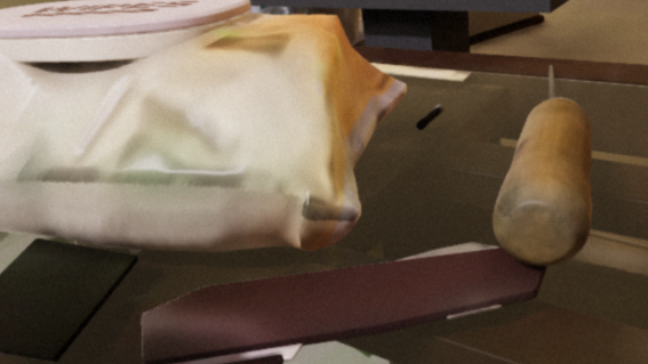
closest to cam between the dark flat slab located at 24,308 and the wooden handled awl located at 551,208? the wooden handled awl
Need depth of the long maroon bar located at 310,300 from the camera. 0.176 m
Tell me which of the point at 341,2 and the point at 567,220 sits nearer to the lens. the point at 567,220
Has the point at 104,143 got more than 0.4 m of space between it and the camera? nope
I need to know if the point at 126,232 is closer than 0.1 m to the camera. nope
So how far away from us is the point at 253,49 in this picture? 0.198 m
